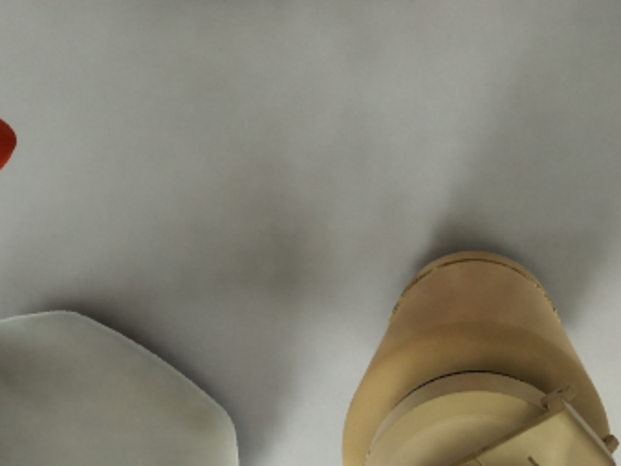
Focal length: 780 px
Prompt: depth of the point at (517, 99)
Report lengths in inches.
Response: 16.7

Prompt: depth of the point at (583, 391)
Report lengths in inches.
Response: 9.2

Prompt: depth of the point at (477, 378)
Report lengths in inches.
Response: 8.7

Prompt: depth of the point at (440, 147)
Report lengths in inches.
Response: 17.1

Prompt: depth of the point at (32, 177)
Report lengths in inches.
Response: 19.1

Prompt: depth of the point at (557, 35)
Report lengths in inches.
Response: 16.4

